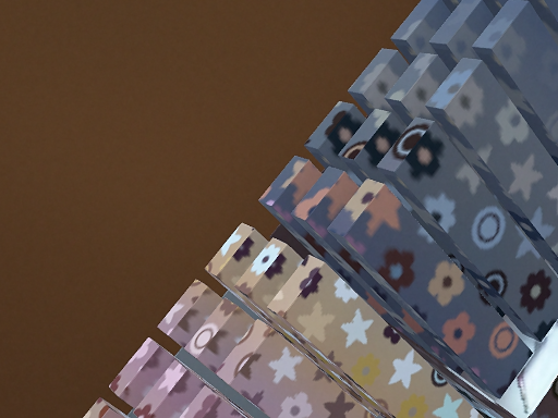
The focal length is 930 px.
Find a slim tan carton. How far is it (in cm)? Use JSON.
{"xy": [366, 361], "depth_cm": 40.9}
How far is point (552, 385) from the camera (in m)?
0.440
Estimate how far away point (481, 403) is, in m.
0.442
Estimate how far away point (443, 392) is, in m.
0.437
